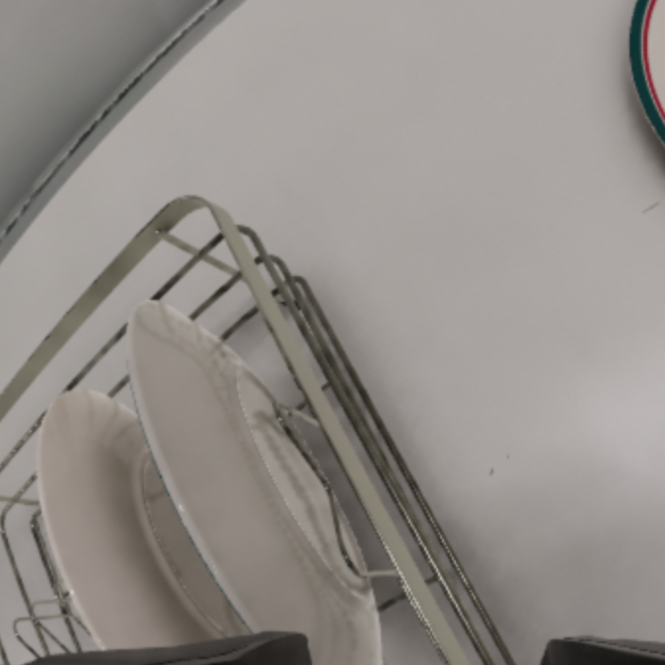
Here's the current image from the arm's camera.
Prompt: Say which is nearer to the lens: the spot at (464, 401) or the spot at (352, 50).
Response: the spot at (464, 401)

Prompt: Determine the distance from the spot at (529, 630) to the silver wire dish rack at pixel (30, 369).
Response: 0.29 meters

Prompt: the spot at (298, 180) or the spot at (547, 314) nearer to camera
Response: the spot at (547, 314)

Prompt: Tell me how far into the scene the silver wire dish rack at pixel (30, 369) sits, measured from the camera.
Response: 0.33 meters

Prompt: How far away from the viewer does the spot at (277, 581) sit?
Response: 0.18 meters

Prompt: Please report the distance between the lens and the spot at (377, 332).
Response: 0.36 meters

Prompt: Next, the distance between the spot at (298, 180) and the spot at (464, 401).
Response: 0.17 meters

